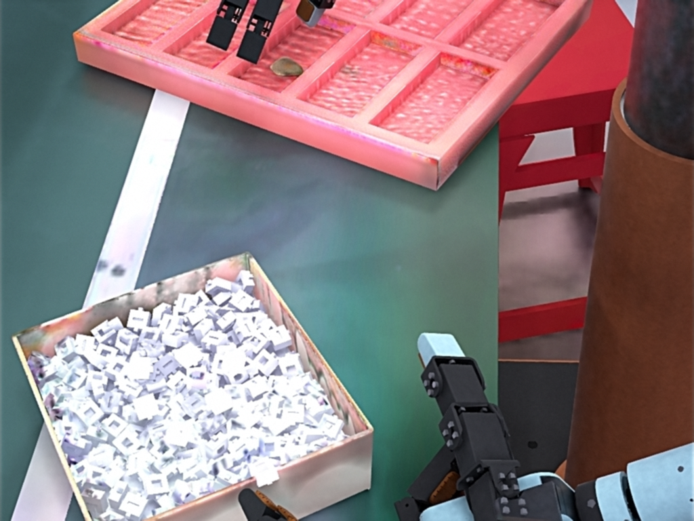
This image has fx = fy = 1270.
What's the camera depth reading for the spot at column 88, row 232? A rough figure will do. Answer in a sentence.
Its depth is about 118cm.
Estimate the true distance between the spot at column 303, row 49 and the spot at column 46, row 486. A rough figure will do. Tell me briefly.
roughly 57cm
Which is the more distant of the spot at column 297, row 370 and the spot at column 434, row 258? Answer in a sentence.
It's the spot at column 434, row 258.
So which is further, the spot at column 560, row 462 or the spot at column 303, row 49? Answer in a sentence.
The spot at column 560, row 462 is further away.
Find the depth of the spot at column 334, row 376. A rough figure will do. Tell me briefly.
Roughly 93cm from the viewpoint.
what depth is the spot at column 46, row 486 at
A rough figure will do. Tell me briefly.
Close to 96cm.
